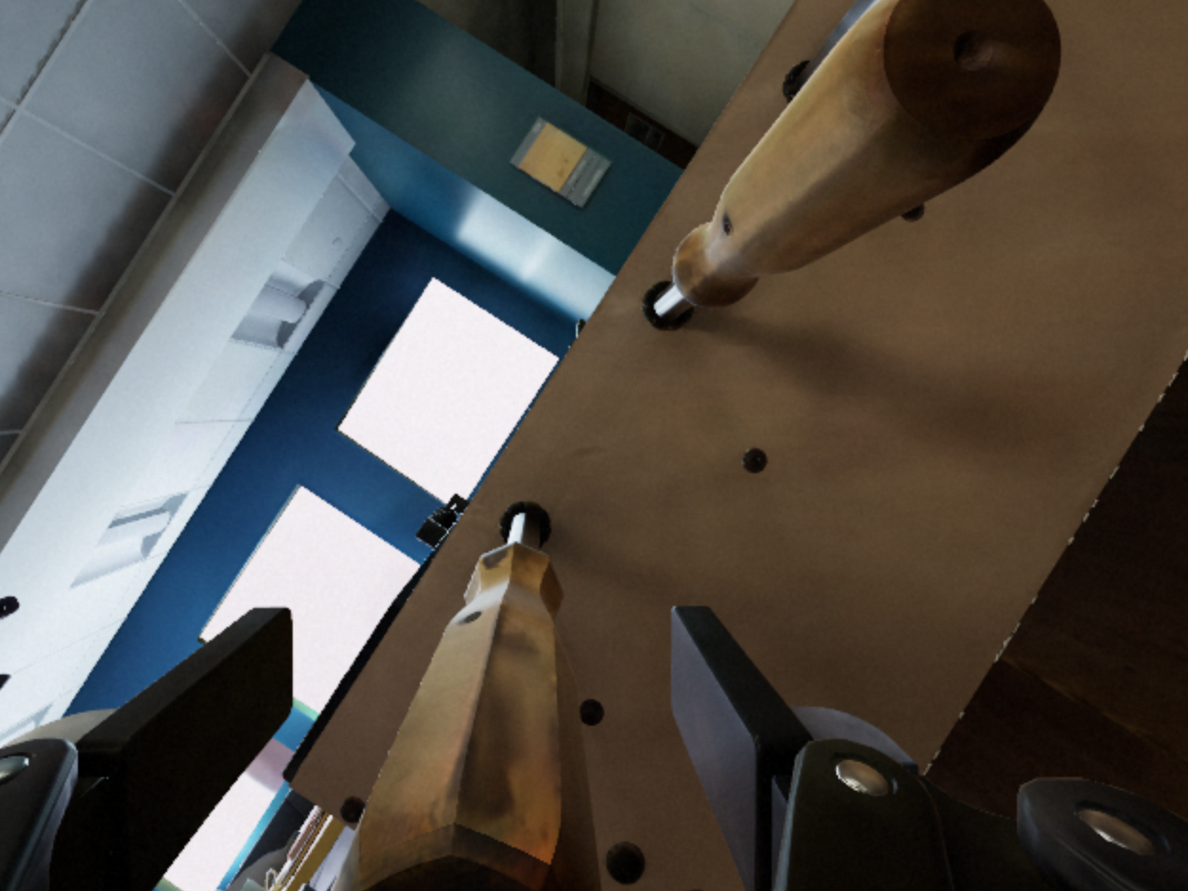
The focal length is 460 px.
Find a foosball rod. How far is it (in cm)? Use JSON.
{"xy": [896, 88], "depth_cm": 7.5}
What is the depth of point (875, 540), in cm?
26.0
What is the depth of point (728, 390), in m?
0.263
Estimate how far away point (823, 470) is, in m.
0.261
